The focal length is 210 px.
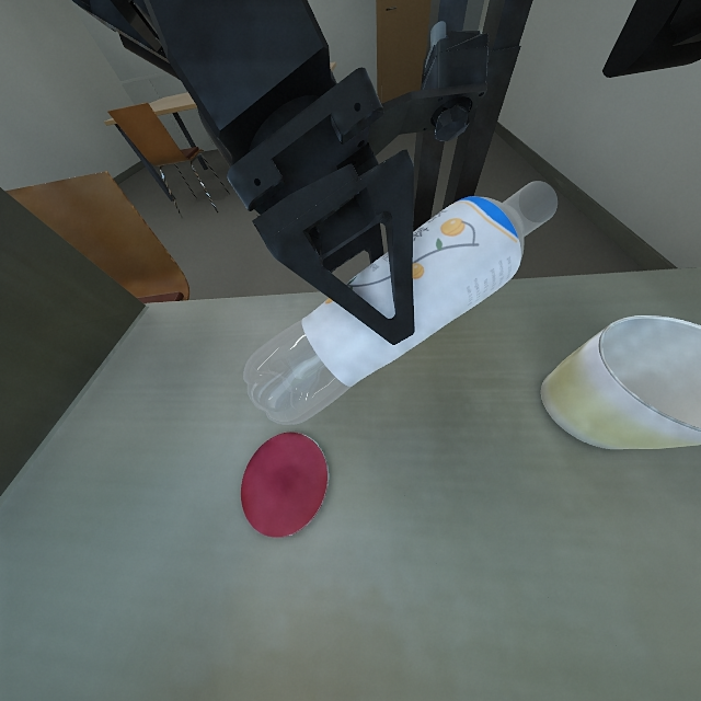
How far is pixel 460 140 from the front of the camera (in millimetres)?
472

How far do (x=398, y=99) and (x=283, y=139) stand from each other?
0.071m

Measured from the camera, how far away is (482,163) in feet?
1.527

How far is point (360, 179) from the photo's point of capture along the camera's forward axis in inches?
3.21

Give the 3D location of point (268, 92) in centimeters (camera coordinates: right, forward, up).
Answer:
(-3.3, 8.5, 10.4)

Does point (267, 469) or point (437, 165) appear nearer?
point (267, 469)

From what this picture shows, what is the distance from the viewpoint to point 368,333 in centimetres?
12.0

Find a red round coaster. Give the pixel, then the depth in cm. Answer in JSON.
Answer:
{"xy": [282, 478], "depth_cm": 21.4}

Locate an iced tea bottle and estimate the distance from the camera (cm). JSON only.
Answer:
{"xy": [458, 245], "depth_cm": 11.0}

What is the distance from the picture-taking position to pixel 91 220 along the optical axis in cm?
74.1

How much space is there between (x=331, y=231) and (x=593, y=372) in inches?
8.57

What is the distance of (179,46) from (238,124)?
28mm

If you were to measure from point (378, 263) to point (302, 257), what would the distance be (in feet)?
0.175

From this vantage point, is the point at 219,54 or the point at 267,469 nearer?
the point at 219,54

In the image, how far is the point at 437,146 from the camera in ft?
1.452

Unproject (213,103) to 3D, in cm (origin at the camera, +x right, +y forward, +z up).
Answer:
(-5.5, 8.5, 9.9)

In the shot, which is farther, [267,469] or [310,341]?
[267,469]

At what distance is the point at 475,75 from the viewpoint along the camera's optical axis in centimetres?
10.5

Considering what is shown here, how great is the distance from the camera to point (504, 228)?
0.353ft
